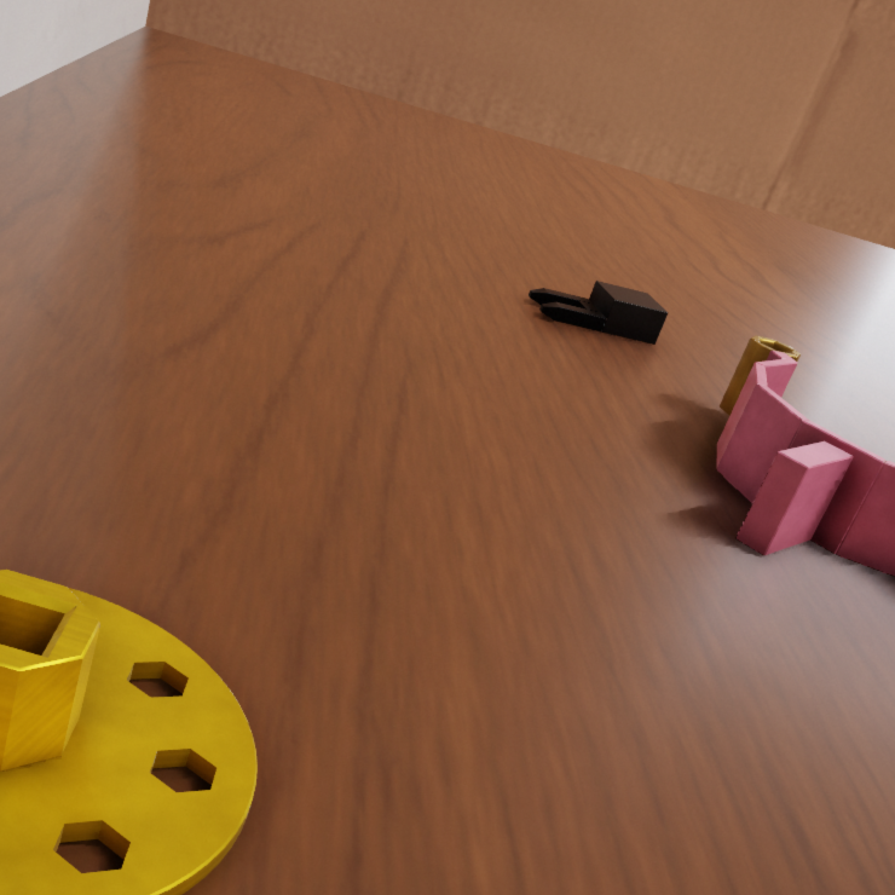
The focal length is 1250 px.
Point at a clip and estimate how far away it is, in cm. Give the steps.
Location: (606, 300)
Opposite edges: (530, 290), (663, 321)
Size in pixels = sqrt((663 - 530)^2 + (321 - 290)^2) = 137 px
Real size: about 4.6 cm
Depth = focal length * real size / size in pixels = 1250 * 4.6 / 137 = 42.0 cm
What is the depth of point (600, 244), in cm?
54.6
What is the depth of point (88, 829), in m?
0.148
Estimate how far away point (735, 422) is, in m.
0.325
